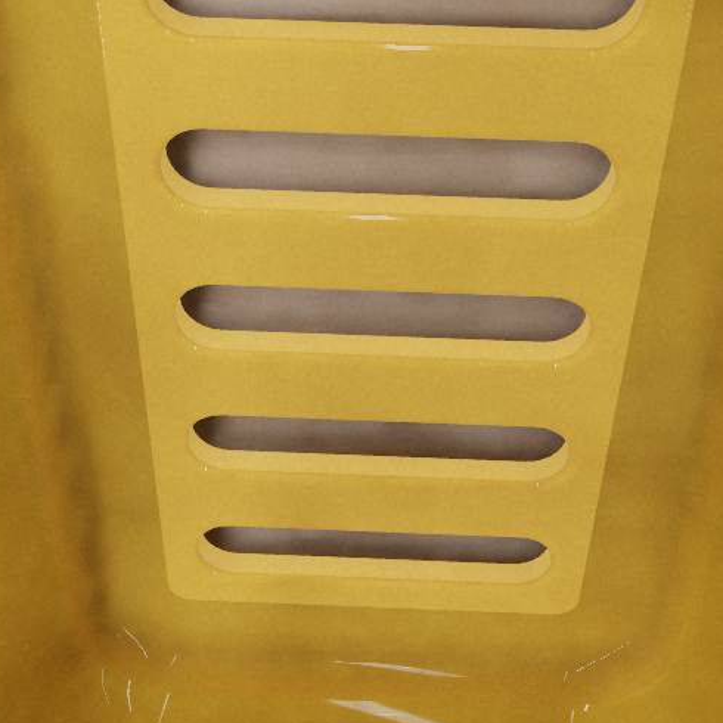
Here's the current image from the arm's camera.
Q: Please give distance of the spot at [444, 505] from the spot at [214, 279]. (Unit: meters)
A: 0.038
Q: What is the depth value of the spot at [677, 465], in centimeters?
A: 15.2
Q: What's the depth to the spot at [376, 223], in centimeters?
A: 13.4
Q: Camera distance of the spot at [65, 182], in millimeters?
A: 132
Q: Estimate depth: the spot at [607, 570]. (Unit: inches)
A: 6.4
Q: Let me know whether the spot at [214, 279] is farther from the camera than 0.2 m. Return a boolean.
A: false
